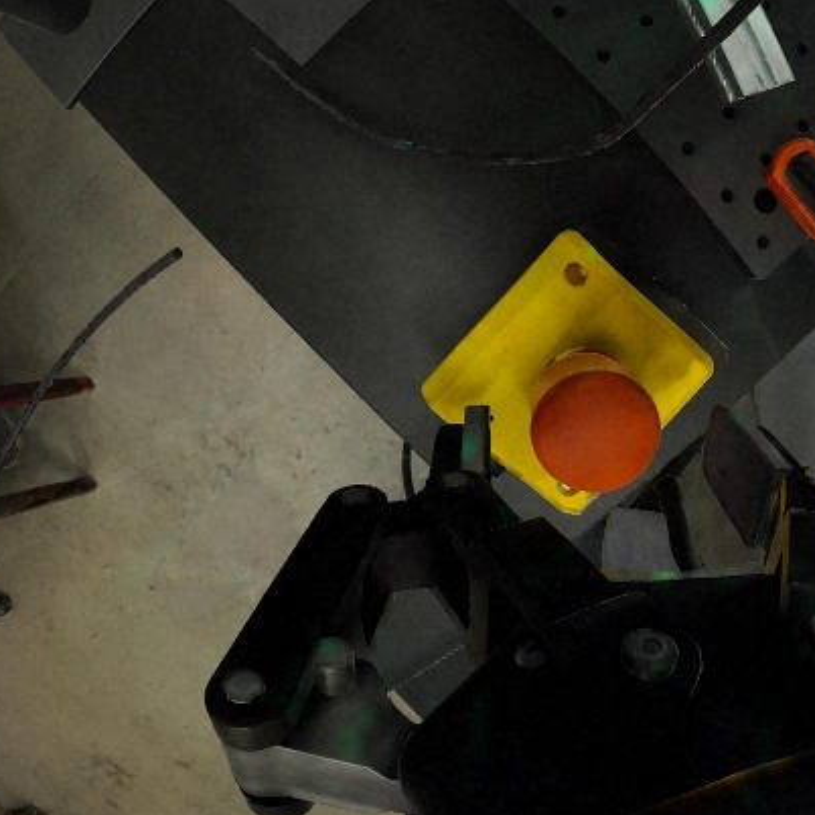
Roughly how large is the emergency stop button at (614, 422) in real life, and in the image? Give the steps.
Physical size ~ 3.6 cm
Edge pixels: (531, 422), (660, 422)
Apparent size = 660 - 531 = 129 px
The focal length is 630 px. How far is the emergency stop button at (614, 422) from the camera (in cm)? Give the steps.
Distance = focal length * physical size / apparent size = 630 * 3.6 / 129 = 17.6 cm
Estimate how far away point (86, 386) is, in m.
1.112
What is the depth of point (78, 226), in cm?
105.5
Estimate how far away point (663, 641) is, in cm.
6.7
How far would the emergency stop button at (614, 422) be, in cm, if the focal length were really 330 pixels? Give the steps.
Distance = focal length * physical size / apparent size = 330 * 3.6 / 129 = 9.2 cm
